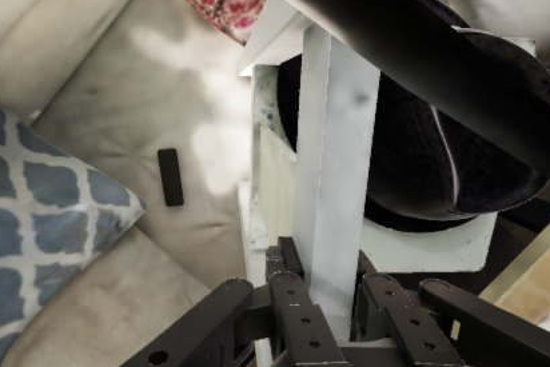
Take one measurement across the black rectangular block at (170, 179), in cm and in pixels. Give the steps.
Physical span ≈ 12.2 cm
Edge pixels: (166, 148), (175, 206)
Apparent span = √((175 − 166)² + (206 − 148)²) = 59 px
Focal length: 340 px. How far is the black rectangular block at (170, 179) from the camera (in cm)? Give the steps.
Distance from the camera = focal length × physical span / apparent span = 340 × 12.2 / 59 = 70.3 cm
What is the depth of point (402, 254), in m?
0.402
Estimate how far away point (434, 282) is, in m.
0.120
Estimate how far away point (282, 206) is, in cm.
20.6
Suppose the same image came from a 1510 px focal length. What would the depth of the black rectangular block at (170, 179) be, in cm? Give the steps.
Distance from the camera = focal length × physical span / apparent span = 1510 × 12.2 / 59 = 312.2 cm
